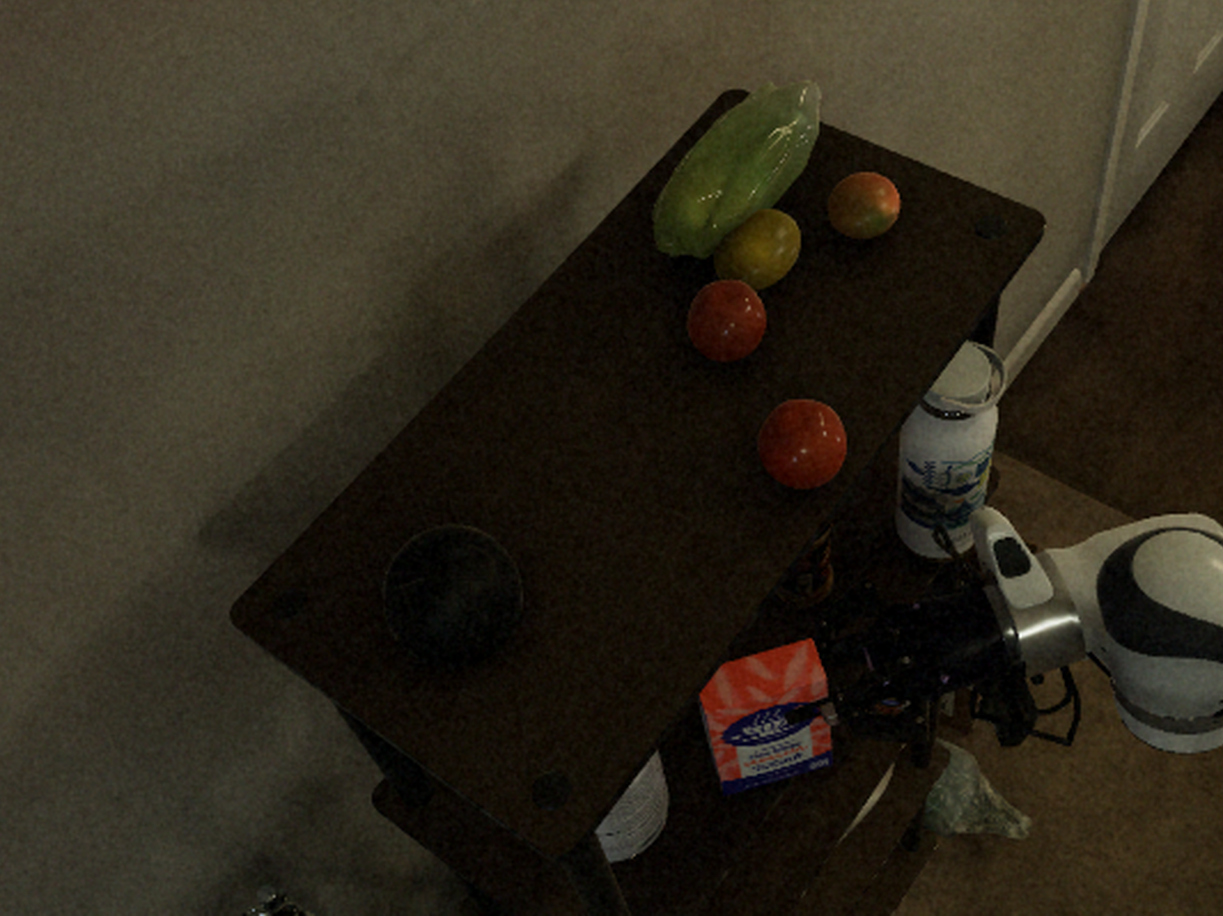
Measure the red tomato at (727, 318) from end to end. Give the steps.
True span: about 5.7 cm
Endpoints: (727, 280), (727, 362)
Span in pixels = 362 - 280 = 82 px
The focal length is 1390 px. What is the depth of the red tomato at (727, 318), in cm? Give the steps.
Distance from the camera = focal length * true span / span in pixels = 1390 * 5.7 / 82 = 96.6 cm
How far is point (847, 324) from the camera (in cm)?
101.0
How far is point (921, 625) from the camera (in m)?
1.07
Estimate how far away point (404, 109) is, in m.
1.04
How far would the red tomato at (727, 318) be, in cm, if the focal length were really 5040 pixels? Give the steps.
Distance from the camera = focal length * true span / span in pixels = 5040 * 5.7 / 82 = 350.3 cm
